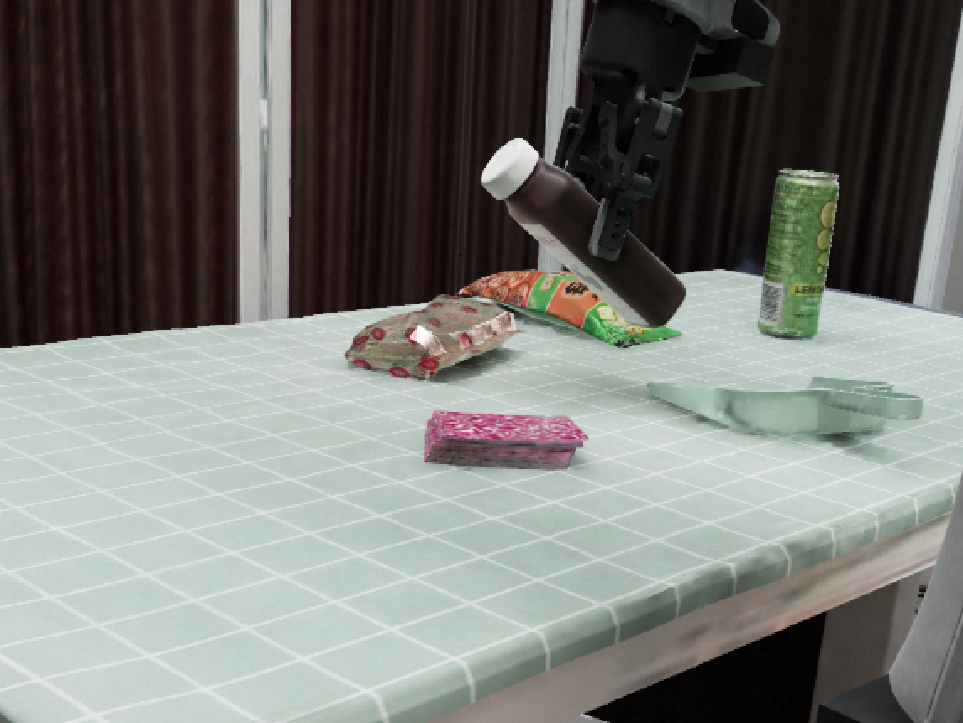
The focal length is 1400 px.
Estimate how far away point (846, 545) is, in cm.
78.8
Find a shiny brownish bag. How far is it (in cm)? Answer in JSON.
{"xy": [464, 320], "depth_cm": 109.7}
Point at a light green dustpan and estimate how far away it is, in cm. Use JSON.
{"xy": [834, 401], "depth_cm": 93.9}
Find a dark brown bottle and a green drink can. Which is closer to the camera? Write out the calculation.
Dark brown bottle: pixel (646, 301), depth ~ 98.1 cm
Green drink can: pixel (802, 284), depth ~ 126.6 cm
Comparison: 98.1 < 126.6
Answer: dark brown bottle
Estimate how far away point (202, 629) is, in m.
0.59
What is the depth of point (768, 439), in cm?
94.8
